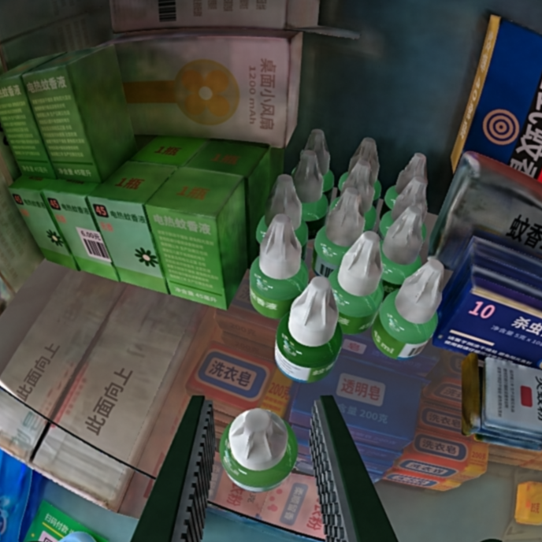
I need to point straight at the green product box @ (75, 90). How much left/right, how much up/down? Use millimeters. Return JSON. Count right and down as positive. Answer: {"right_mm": -106, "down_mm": -148}
How much reach is still needed along the approach axis to get level with the green product box @ (75, 90)? Use millimeters. Return JSON. Answer: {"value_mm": 84}
How far are the fingers' ends from the spot at (220, 225)? Use millimeters. Return JSON. Answer: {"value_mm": 117}
Before grasping the spot at (484, 10), should you move the gripper right? Return JSON. Answer: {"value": true}
How much more must the gripper move forward for its fingers to be level with the spot at (484, 10)? Use millimeters. Return JSON. Answer: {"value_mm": 118}
